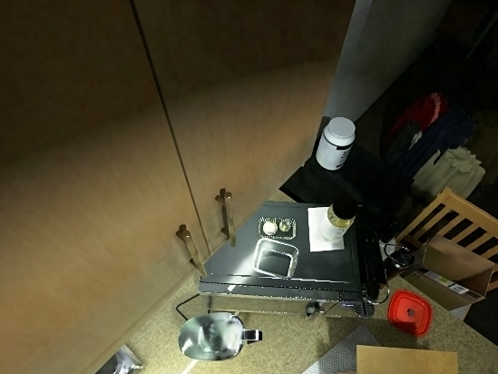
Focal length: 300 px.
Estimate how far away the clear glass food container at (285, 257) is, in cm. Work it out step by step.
True size ≈ 13.7 cm
Edge pixels: (255, 252), (297, 264)
Size in the image = √((297 - 255)² + (264 - 252)²) = 44 px
Depth = focal length · true size / size in the image = 300 · 13.7 / 44 = 93.4 cm
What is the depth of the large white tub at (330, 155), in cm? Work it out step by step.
True size ≈ 25.7 cm
Edge pixels: (324, 167), (346, 118)
Size in the image = √((346 - 324)² + (167 - 118)²) = 54 px
Depth = focal length · true size / size in the image = 300 · 25.7 / 54 = 142.8 cm
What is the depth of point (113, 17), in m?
0.21
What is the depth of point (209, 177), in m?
0.46
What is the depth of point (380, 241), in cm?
159.9
